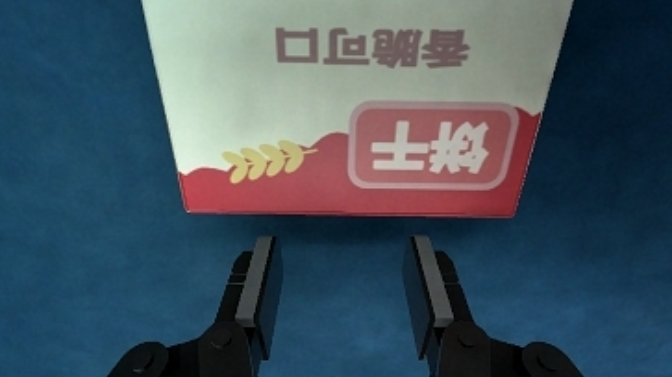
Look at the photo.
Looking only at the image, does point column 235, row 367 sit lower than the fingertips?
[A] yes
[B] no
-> A
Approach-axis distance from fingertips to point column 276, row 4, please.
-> 0.5 centimeters.
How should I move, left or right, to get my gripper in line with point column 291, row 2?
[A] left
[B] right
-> A
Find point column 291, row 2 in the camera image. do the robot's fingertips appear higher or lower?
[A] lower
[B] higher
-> A
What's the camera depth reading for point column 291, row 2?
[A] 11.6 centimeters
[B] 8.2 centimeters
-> B
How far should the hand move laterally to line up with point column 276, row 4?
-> Left: 1.6 centimeters.
